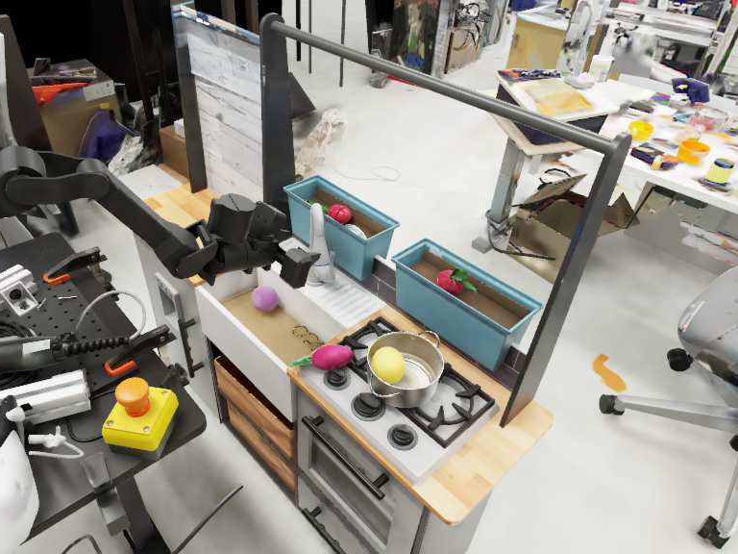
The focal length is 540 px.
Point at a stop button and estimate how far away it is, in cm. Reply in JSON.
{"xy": [146, 425], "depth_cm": 67.8}
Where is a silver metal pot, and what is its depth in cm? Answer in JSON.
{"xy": [417, 390], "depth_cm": 86.6}
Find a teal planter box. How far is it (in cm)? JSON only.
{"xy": [454, 313], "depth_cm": 95.5}
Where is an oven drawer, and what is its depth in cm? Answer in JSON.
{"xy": [329, 528], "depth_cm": 123.3}
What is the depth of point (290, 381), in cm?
102.5
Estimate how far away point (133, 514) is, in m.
1.175
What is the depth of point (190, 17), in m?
1.208
